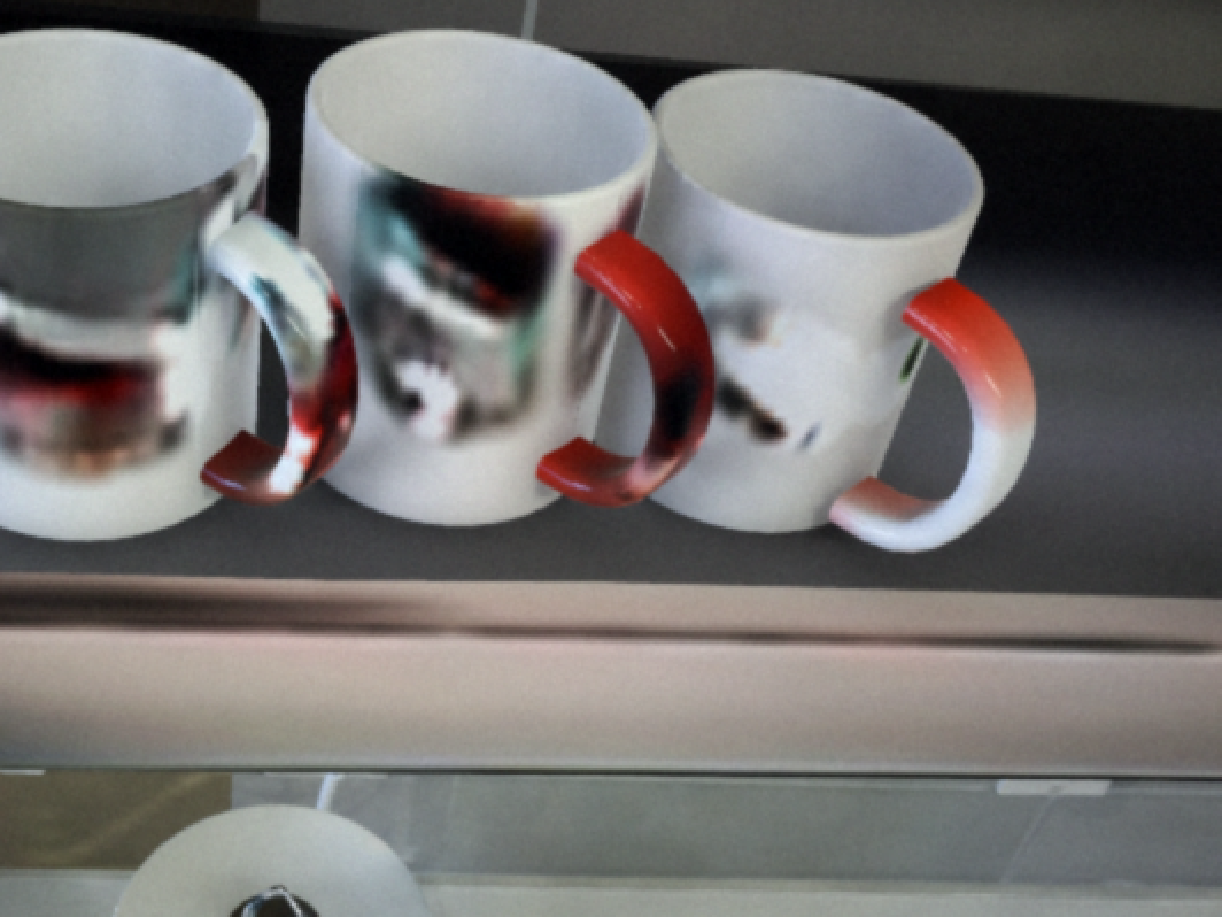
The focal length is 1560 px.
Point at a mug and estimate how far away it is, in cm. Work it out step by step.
Position in the image: (106, 396)
Opposite edges: (90, 30), (158, 528)
Span in the image = √((158 - 90)² + (528 - 30)²) = 503 px
Actual span ≈ 11.9 cm
Depth = focal length · actual span / span in the image = 1560 · 11.9 / 503 = 36.9 cm
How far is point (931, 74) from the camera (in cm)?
63.4
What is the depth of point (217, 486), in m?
0.371
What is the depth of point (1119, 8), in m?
0.620
